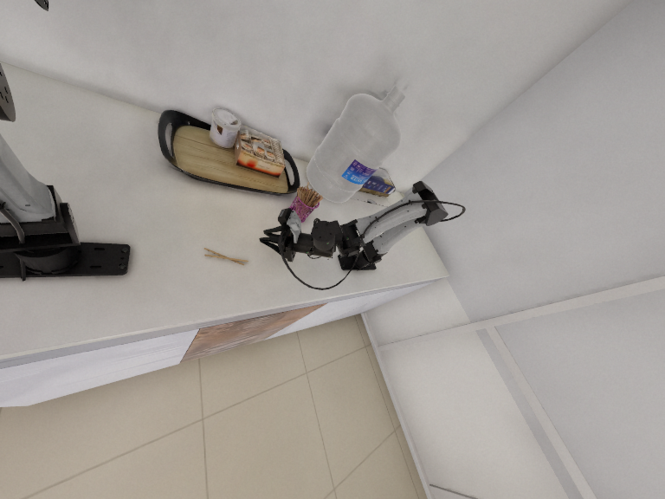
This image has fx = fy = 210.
How much extra depth does the spot at pixel <451, 142> have over the spot at pixel <554, 294>?
Options: 26 centimetres | 16 centimetres | 9 centimetres
26 centimetres
Need depth of the white jar located at <222, 137> from the camera.
Options: 335 centimetres | 201 centimetres | 121 centimetres | 73 centimetres
73 centimetres
Camera-to-clear water jug located at <360, 131> range?
Options: 152 centimetres | 74 centimetres
74 centimetres
is the spot at pixel <607, 37> nearer to camera compared to the spot at pixel <414, 327>
Options: No | Yes
Yes
Which is closest to the camera between the spot at pixel <128, 476> and the spot at pixel <475, 455>?
Options: the spot at pixel <475, 455> | the spot at pixel <128, 476>
the spot at pixel <128, 476>
Give me the depth of the spot at pixel <642, 90>.
Options: 40 centimetres | 83 centimetres | 170 centimetres | 20 centimetres
83 centimetres
